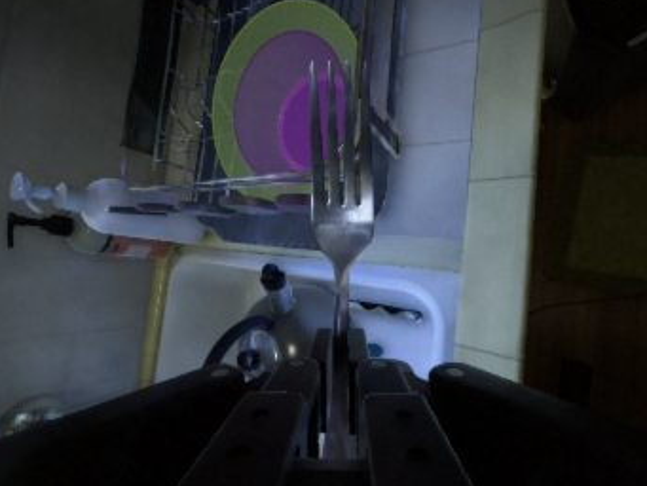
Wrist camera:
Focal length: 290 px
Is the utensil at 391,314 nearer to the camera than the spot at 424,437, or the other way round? The spot at 424,437
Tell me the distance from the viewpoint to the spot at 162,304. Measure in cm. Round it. 54 centimetres
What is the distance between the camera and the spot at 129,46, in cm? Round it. 50 centimetres
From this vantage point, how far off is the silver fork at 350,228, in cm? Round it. 13 centimetres
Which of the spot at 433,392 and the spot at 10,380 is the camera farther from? The spot at 10,380
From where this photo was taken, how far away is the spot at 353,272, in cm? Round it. 35 centimetres
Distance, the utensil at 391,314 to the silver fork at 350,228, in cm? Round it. 37 centimetres
